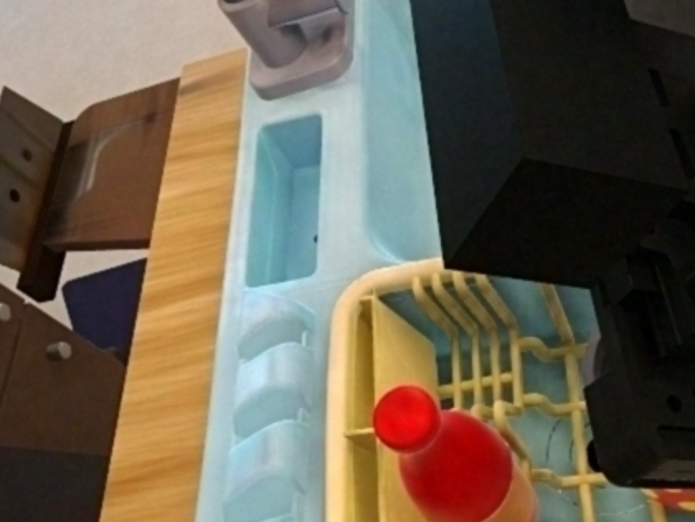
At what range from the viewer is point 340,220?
0.359 metres

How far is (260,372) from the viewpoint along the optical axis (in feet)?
1.008

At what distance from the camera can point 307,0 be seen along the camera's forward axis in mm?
378

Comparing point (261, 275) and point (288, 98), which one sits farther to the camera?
point (288, 98)

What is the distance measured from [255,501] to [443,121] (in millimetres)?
202

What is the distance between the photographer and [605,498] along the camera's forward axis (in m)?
0.306

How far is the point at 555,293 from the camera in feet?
1.026

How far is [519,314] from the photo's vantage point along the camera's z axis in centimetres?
33.4

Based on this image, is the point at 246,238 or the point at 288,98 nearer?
the point at 246,238

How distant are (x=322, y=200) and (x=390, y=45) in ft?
0.405

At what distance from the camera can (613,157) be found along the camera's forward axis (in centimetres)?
10.3

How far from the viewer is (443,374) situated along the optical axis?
0.361 m

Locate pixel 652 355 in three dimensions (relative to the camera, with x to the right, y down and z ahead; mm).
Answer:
(59, 18, 154)

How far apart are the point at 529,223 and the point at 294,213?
12.59 inches

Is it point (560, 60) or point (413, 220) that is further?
point (413, 220)

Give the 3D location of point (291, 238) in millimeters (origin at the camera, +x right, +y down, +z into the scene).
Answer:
(-28, -11, 415)

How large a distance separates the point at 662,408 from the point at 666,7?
71mm
